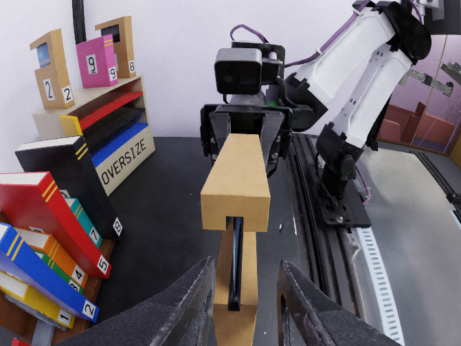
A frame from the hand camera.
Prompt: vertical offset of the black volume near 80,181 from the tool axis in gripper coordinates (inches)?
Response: 0.7 inches down.

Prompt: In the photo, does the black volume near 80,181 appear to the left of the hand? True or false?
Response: True.

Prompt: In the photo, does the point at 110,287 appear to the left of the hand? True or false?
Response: True.

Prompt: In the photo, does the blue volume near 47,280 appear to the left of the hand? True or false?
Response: True.

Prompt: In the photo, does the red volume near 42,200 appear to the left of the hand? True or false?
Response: True.

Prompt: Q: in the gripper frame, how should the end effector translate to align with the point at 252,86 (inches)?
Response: 0.1 inches to the right; 3.4 inches up.

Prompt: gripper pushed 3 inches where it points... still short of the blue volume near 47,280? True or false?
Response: False.

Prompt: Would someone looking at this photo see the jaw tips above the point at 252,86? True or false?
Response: False.

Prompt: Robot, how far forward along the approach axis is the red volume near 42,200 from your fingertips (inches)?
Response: Approx. 2.9 inches.

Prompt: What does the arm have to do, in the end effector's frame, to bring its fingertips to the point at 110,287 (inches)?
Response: 9.3 inches to the left; 7.7 inches down; 5.2 inches forward.

